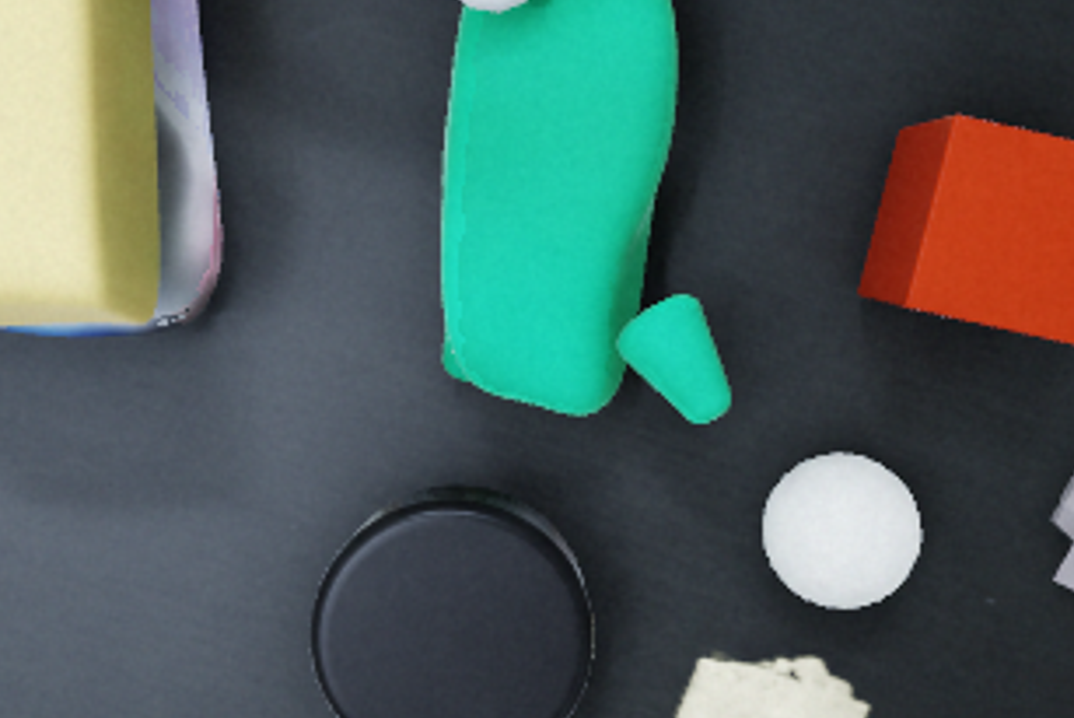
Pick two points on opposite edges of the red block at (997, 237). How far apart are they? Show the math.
Actual size ≈ 4.3 cm
Endpoints: (978, 322), (1023, 130)
Apparent size = √((1023 − 978)² + (322 − 130)²) = 197 px
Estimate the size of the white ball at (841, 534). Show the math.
Actual size ≈ 3.9 cm
Endpoints: (841, 451), (841, 609)
Apparent size = 609 − 451 = 158 px
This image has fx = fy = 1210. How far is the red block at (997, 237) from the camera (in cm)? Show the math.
Distance = focal length × actual size / apparent size = 1210 × 4.3 / 197 = 26.4 cm
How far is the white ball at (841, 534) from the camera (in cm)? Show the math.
Distance = focal length × actual size / apparent size = 1210 × 3.9 / 158 = 29.9 cm
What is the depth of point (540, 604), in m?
0.30
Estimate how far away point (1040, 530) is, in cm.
32.7
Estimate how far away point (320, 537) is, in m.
0.33
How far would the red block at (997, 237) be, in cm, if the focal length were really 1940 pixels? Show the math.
Distance = focal length × actual size / apparent size = 1940 × 4.3 / 197 = 42.3 cm
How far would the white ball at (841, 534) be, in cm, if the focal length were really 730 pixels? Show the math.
Distance = focal length × actual size / apparent size = 730 × 3.9 / 158 = 18.0 cm
